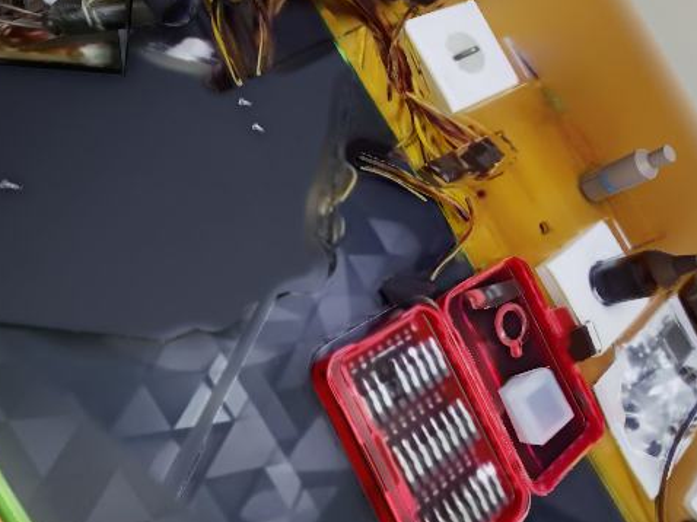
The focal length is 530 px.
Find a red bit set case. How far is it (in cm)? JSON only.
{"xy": [403, 457], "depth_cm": 34.7}
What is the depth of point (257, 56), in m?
0.391
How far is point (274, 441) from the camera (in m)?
0.321
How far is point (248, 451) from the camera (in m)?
0.312
